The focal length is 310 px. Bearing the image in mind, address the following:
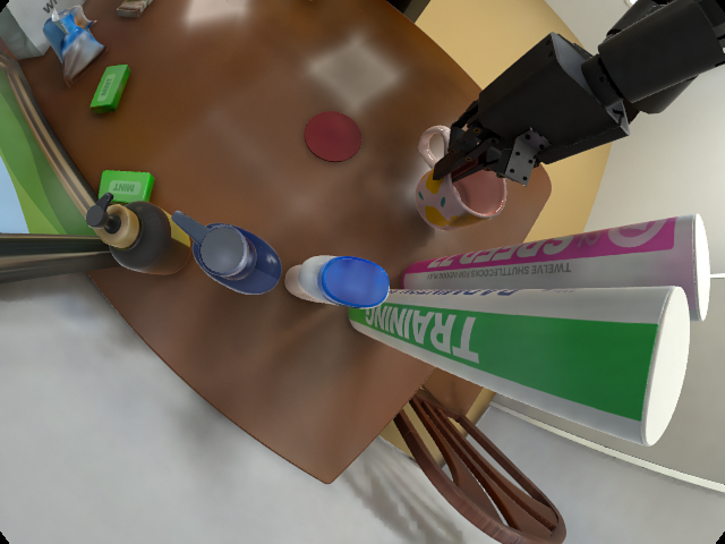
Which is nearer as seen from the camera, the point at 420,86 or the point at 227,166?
the point at 227,166

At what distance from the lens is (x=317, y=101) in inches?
17.46

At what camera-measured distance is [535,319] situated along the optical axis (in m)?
0.128

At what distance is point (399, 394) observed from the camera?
0.464m

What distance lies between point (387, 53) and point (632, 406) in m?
0.630

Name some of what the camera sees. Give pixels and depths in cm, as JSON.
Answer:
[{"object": "tissue pack", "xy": [94, 50], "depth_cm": 29.3}, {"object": "pump bottle", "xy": [171, 248], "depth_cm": 28.9}, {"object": "white body wash bottle", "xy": [364, 285], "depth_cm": 23.6}, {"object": "brown chair", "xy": [468, 493], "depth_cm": 37.6}]

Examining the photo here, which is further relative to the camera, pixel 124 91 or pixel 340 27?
pixel 340 27

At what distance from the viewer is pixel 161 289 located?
1.191ft

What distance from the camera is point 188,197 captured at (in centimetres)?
38.0

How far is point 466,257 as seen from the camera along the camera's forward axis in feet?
1.095

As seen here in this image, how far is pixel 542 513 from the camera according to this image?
1.320ft

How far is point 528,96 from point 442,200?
0.668 ft

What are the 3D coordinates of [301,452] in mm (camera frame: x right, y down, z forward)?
(-93, 278, 411)

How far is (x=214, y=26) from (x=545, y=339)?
65.2 cm

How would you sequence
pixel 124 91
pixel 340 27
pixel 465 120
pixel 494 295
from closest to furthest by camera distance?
pixel 494 295 → pixel 465 120 → pixel 124 91 → pixel 340 27

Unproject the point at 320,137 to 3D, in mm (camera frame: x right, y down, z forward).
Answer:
(-65, -206, 439)

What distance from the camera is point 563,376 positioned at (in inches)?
4.04

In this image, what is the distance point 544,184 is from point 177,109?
74.1 cm
